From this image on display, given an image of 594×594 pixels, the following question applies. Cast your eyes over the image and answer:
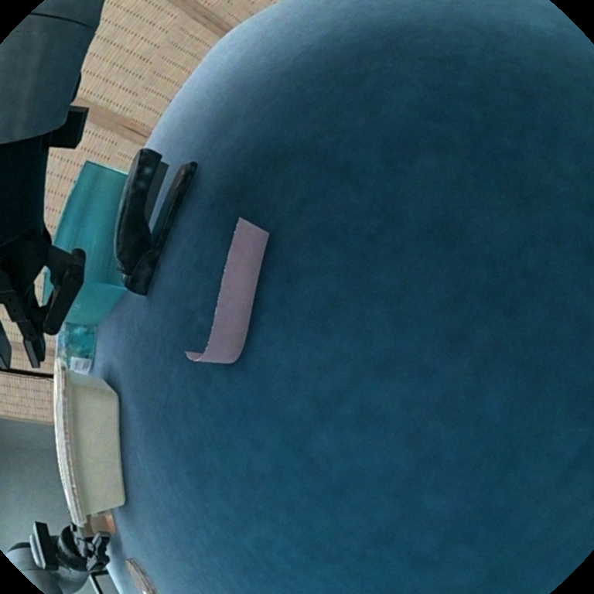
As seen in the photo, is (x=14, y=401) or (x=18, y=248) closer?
(x=18, y=248)

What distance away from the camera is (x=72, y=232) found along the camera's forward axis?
8.32 inches

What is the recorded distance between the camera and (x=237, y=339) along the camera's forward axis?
113mm

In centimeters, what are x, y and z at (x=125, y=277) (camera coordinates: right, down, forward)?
(-14.3, -1.6, 19.2)

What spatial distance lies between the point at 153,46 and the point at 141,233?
3.053 feet

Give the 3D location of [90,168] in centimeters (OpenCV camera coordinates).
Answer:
(-26.1, -16.2, 24.1)

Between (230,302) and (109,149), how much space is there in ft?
3.318

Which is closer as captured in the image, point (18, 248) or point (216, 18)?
point (18, 248)

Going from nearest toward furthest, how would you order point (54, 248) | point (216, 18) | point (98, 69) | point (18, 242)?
point (18, 242), point (54, 248), point (98, 69), point (216, 18)

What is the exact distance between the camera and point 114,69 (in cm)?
51.3

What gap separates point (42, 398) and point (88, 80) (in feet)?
4.351

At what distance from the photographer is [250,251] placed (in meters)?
0.113

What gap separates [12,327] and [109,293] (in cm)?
100.8

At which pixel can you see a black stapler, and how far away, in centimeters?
[135,209], 17.2 centimeters

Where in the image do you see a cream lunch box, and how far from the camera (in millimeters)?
(90, 412), 190 millimeters

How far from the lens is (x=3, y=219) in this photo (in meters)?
0.059

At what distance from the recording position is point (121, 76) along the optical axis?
545 mm

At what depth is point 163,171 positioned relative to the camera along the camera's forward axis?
18.1 cm

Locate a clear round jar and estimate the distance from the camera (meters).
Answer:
(76, 349), 0.307 meters

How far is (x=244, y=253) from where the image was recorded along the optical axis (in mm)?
110
